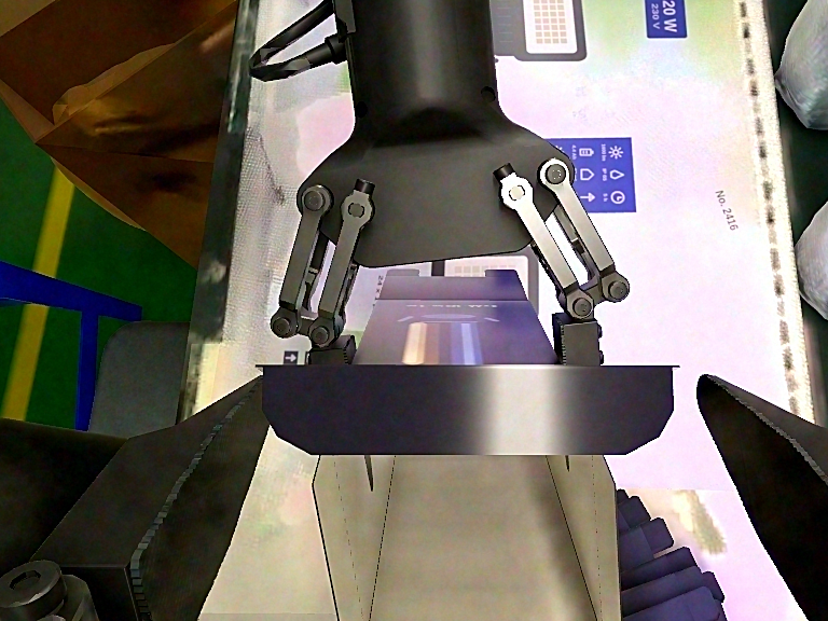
<question>My fingers vs pixel (803,327): how far apart, left to right?</question>
<answer>Right by 0.244 m.</answer>
<question>You're trying to reach pixel (733,181). Move left or right?</question>
<answer>Right.</answer>
<question>What distance is pixel (733,181) from the camera at?</question>
<answer>0.468 m.</answer>
